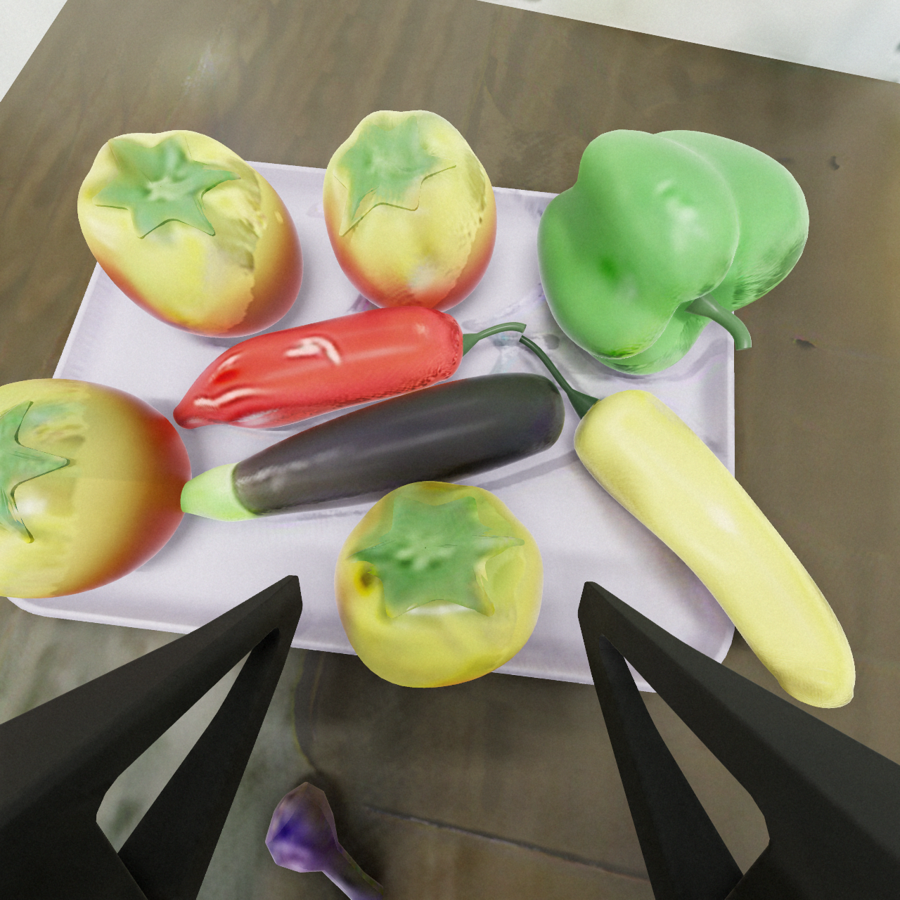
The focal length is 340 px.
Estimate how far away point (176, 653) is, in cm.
6.6
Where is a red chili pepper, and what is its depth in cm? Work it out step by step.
Pixel: (311, 360)
Opposite edges: (178, 403), (462, 332)
Apparent size = √((462 - 178)² + (403 - 332)²) = 293 px
Actual size ≈ 12.3 cm
Distance from the camera = focal length × actual size / apparent size = 340 × 12.3 / 293 = 14.3 cm
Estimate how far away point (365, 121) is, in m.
0.119
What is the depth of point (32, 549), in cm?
9.9
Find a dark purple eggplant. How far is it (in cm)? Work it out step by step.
Pixel: (462, 410)
Opposite edges: (180, 506), (563, 401)
Apparent size = √((563 - 180)² + (506 - 401)²) = 397 px
Actual size ≈ 15.2 cm
Distance from the camera = focal length × actual size / apparent size = 340 × 15.2 / 397 = 13.0 cm
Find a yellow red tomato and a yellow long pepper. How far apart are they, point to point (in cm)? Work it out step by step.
Yellow red tomato: at (412, 591), depth ≈ 8.6 cm
Yellow long pepper: at (797, 629), depth ≈ 10.8 cm
Difference in the image plane ≈ 12.1 cm
Depth difference = 10.8 - 8.6 = 2.2 cm
Distance = √(difference in the image plane² + depth difference²) = √(12.1² + 2.2²) = 12.3 cm
